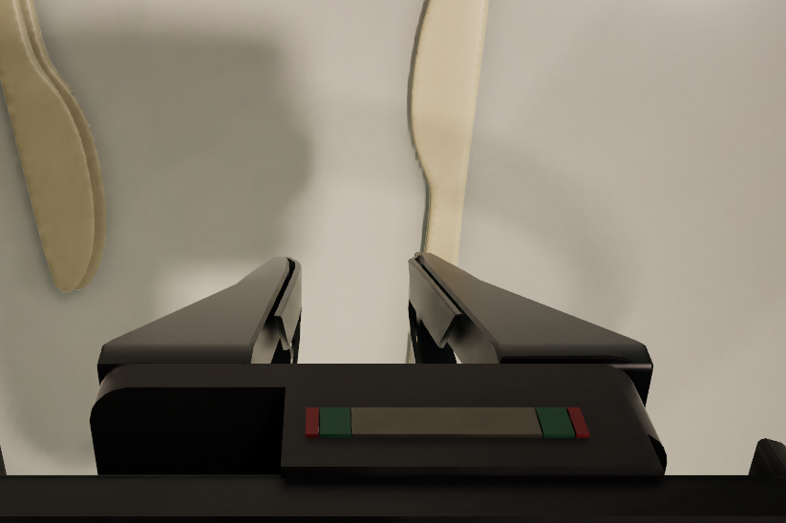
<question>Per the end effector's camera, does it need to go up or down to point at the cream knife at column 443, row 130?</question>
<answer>Up</answer>
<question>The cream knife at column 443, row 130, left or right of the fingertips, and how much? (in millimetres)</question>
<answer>Right: 25 mm</answer>
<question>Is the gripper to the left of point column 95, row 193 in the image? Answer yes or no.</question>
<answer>No</answer>
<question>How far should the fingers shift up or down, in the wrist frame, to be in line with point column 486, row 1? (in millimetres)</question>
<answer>Up: 48 mm</answer>
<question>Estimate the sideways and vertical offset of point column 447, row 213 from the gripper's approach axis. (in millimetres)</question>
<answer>Right: 27 mm, down: 10 mm</answer>
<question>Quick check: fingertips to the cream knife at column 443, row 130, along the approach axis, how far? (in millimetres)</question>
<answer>Around 58 mm</answer>
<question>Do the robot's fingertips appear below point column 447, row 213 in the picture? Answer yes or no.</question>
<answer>Yes</answer>
